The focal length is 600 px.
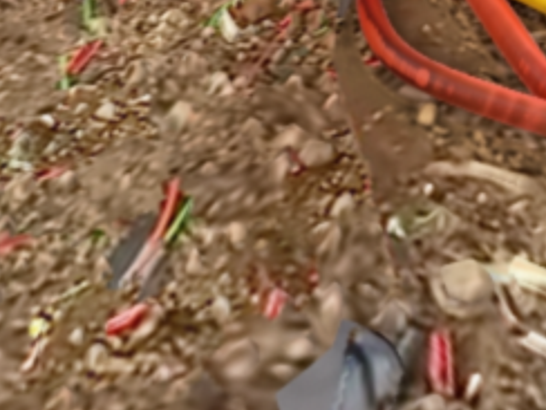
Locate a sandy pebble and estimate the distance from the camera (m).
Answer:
[459, 287], 0.148 m

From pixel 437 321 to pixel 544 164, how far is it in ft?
0.195

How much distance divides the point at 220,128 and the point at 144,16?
0.063 meters

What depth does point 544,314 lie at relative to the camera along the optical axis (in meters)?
0.146

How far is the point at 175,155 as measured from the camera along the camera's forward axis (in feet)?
0.625

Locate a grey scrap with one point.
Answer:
[339, 390]

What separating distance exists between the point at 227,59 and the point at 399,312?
0.354 feet

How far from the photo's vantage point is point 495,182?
168 millimetres

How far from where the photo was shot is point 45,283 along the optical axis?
0.175m

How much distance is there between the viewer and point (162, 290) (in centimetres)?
16.8

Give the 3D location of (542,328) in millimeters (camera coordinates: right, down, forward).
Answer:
(69, 31, 145)

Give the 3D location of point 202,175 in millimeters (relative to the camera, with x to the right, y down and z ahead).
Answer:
(-20, -9, 185)

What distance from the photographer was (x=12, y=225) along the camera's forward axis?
185 mm

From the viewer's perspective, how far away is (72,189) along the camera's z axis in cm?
19.0

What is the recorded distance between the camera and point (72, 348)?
0.537ft
